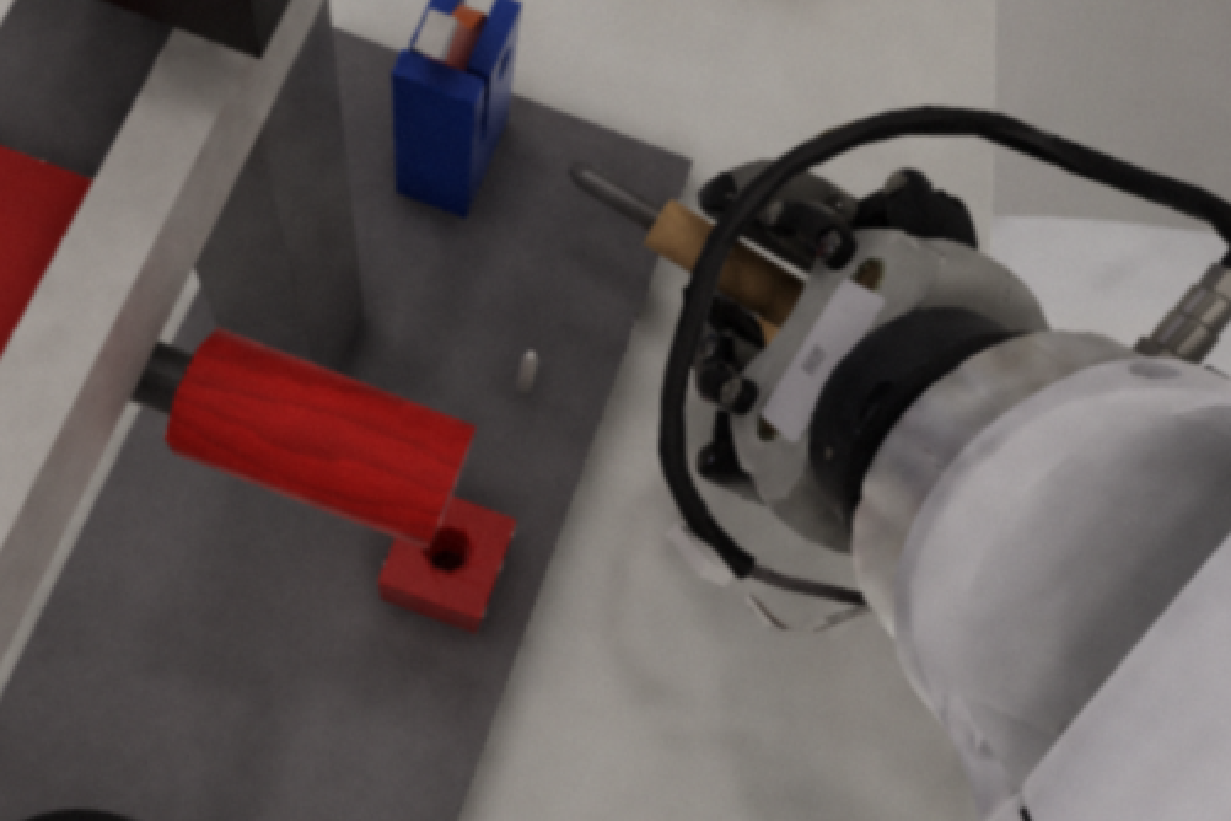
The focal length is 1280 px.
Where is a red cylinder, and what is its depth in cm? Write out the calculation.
Location: (310, 433)
Opposite edges: (145, 371), (454, 488)
Span in the image = √((454 − 145)² + (488 − 371)²) = 330 px
Physical span ≈ 5.2 cm
Distance = focal length × physical span ÷ span in the image = 1280 × 5.2 ÷ 330 = 20.2 cm
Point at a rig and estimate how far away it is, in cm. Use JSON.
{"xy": [126, 718], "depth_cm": 38.1}
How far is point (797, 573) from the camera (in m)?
0.430
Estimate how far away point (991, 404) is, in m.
0.230
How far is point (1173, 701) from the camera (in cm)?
17.3
